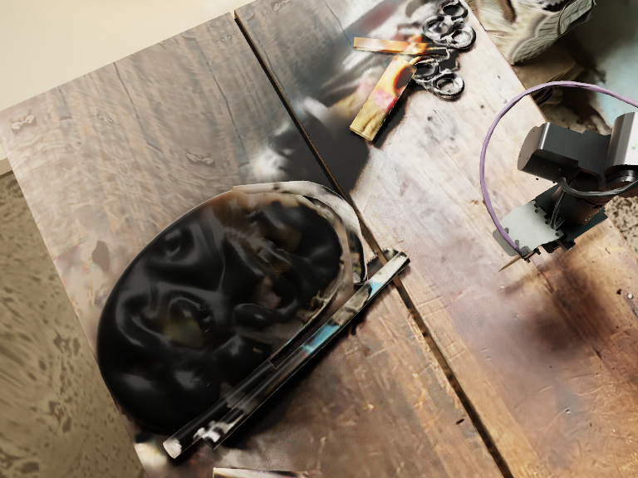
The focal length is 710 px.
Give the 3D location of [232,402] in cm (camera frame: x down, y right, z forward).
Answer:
(22.1, -11.7, 95.4)

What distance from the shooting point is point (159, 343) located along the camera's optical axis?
0.963m

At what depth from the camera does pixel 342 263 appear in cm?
103.0

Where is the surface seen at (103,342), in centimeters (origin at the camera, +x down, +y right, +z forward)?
(14.1, -29.4, 96.6)

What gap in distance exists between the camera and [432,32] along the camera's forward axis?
114.9 centimetres

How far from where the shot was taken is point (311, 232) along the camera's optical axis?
1.025 m

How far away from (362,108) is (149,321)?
1.492ft

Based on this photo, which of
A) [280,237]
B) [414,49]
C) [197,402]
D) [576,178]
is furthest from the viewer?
[414,49]

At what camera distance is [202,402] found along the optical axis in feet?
3.112

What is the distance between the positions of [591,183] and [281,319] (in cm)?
44.2

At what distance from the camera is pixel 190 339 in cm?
97.0

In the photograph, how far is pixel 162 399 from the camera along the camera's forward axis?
0.950 metres

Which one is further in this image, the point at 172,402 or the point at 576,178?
the point at 172,402

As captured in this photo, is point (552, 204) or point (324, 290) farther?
point (324, 290)

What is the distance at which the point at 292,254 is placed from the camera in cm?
101.5

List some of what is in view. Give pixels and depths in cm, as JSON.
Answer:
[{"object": "scissors", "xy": [473, 33], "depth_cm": 115.4}, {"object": "flat yellow block", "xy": [393, 88], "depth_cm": 110.7}]

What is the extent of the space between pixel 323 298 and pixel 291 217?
12.7 centimetres

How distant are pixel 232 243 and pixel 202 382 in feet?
0.648
